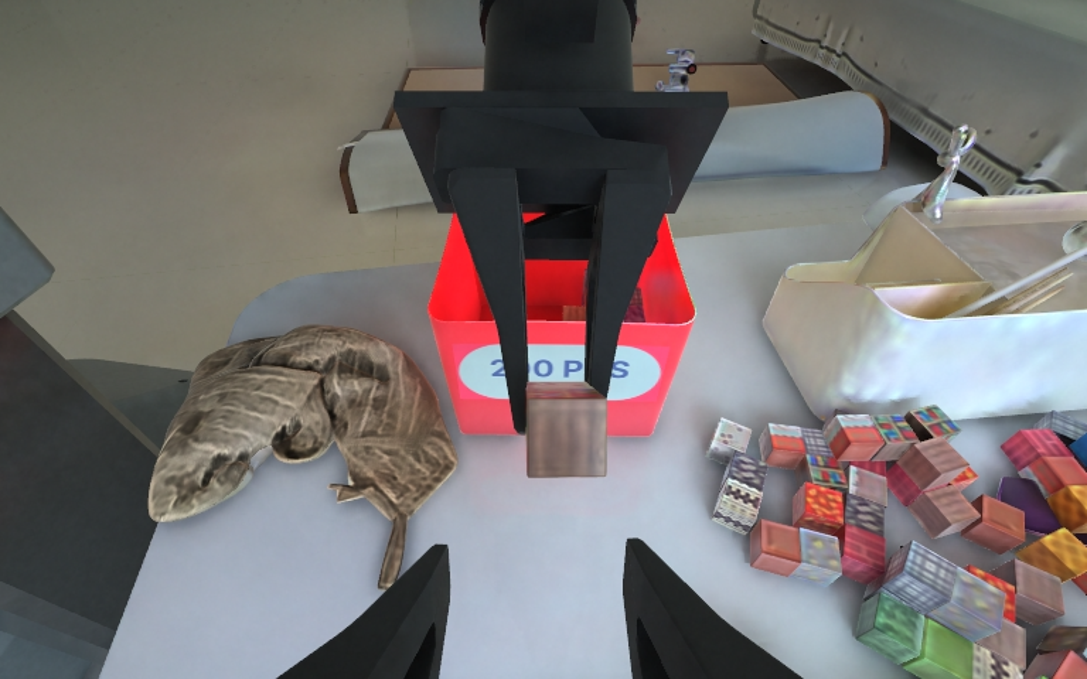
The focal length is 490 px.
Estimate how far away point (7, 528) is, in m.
0.285
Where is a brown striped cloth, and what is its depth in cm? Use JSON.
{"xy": [347, 369], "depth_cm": 34.1}
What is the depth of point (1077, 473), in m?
0.293
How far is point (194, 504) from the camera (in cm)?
28.9
